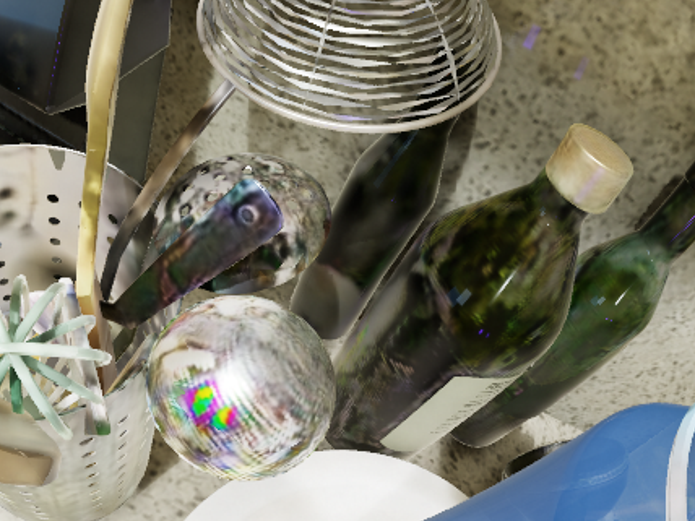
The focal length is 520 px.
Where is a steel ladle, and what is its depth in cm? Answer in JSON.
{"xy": [213, 406], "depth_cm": 12.5}
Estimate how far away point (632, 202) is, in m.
0.27
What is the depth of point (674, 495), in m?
0.06
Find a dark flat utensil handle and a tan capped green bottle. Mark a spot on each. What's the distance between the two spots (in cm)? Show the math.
Dark flat utensil handle: at (174, 275), depth ≈ 16.0 cm
Tan capped green bottle: at (455, 348), depth ≈ 22.0 cm
Difference across the image ≈ 12.1 cm
Depth difference = 22.0 - 16.0 = 6.0 cm
Distance = sqrt(difference across the image^2 + depth difference^2) = sqrt(12.1^2 + 6.0^2) = 13.5 cm
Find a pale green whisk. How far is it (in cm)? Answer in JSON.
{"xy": [20, 344], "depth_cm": 8.5}
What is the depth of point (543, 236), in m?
0.20
